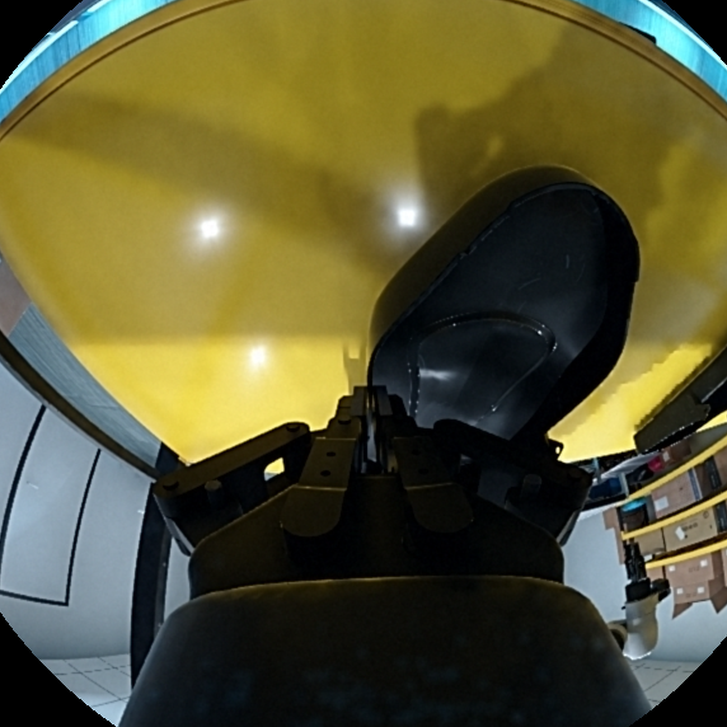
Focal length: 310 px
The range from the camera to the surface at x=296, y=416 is 28.2cm.
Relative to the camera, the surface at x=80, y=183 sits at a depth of 9.8cm.
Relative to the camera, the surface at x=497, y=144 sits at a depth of 9.6cm.
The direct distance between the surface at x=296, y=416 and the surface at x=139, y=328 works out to 15.7cm.
